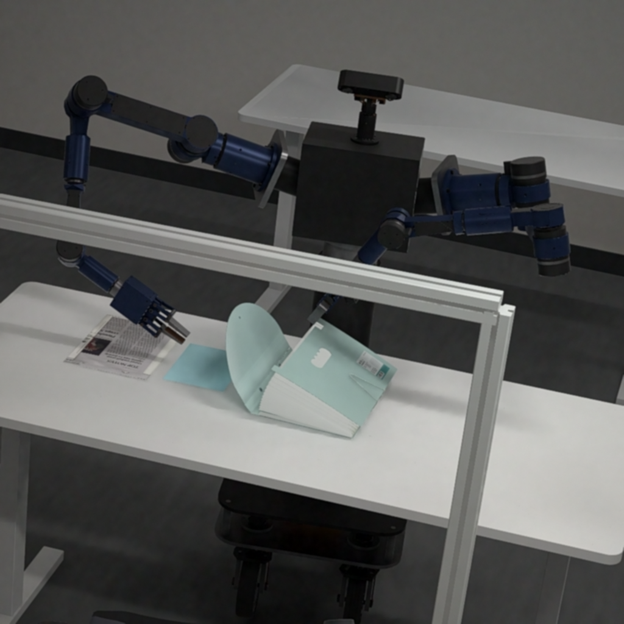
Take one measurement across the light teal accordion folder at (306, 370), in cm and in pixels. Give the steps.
Real size ~ 39.0 cm
Endpoints: (226, 351), (384, 390)
Size in the image = sqrt((384 - 226)**2 + (390 - 351)**2) = 163 px
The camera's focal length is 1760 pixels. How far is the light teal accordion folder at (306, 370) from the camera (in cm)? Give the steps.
Distance from the camera = focal length * real size / size in the image = 1760 * 39.0 / 163 = 421.1 cm
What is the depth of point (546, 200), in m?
4.219
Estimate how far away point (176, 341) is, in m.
4.195
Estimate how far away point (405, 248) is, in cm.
431.8
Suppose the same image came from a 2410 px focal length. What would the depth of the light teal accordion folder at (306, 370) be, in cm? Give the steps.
Distance from the camera = focal length * real size / size in the image = 2410 * 39.0 / 163 = 576.6 cm
